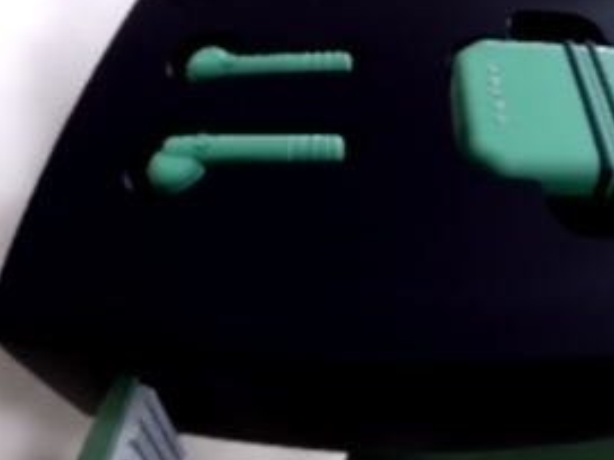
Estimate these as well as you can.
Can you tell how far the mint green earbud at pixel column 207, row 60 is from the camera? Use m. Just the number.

0.129

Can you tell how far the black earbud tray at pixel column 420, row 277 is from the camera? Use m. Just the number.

0.089

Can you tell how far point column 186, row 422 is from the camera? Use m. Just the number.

0.116

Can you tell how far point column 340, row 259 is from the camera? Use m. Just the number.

0.093

